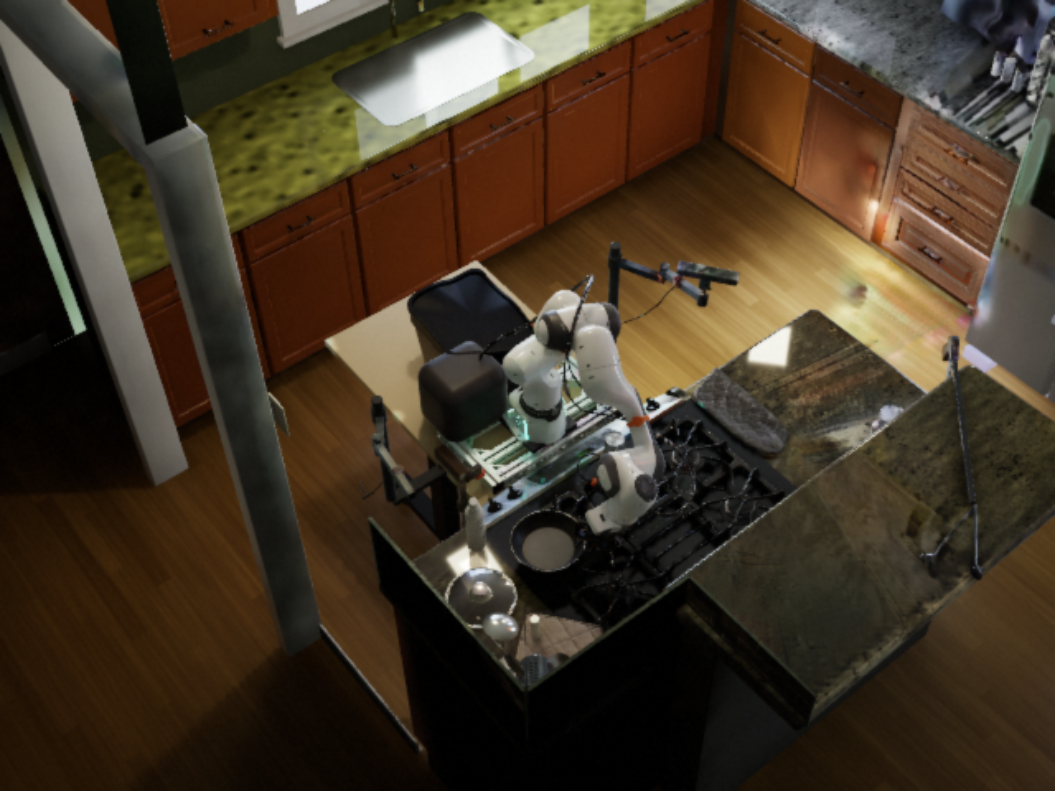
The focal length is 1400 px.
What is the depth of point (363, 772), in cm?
440.9
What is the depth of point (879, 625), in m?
3.470
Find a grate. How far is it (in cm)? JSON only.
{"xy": [642, 541], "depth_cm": 382.8}
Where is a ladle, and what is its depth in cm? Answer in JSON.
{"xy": [508, 631], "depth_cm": 333.3}
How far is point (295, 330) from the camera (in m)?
5.303
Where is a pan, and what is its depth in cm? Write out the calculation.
Location: (533, 544)
Endpoints: (522, 517), (573, 564)
Size in the image = √((573 - 522)² + (564 - 517)²) = 69 px
Actual size ≈ 19.5 cm
Distance = focal length · actual size / size in the image = 1400 · 19.5 / 69 = 395.7 cm
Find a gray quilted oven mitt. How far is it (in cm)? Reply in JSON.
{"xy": [729, 414], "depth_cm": 412.9}
